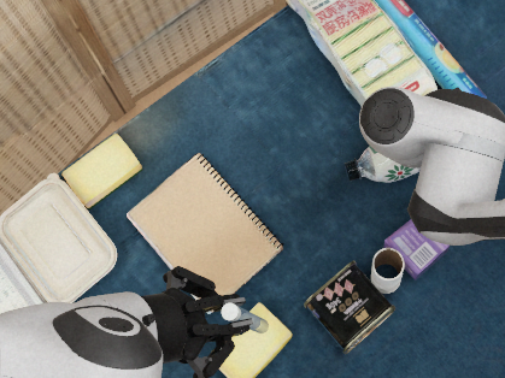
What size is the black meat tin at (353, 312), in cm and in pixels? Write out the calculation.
Real span ≈ 9.7 cm
Opposite edges: (327, 281), (371, 332)
Span in pixels = sqrt((371 - 327)^2 + (332 - 281)^2) = 67 px
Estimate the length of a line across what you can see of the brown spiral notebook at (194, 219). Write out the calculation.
Real span ≈ 20.8 cm
Opposite edges: (161, 183), (248, 280)
Span in pixels = sqrt((248 - 161)^2 + (280 - 183)^2) = 130 px
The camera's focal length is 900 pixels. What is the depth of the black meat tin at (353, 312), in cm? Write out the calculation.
Depth = focal length * real span / span in pixels = 900 * 9.7 / 67 = 130.3 cm
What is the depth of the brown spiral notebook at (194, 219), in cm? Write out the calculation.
Depth = focal length * real span / span in pixels = 900 * 20.8 / 130 = 144.0 cm
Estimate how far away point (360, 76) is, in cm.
140.5
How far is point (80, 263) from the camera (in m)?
1.333
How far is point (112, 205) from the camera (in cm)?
142.0
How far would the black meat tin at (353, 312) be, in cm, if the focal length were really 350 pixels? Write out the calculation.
Depth = focal length * real span / span in pixels = 350 * 9.7 / 67 = 50.7 cm
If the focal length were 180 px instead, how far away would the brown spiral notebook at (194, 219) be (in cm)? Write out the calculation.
Depth = focal length * real span / span in pixels = 180 * 20.8 / 130 = 28.8 cm
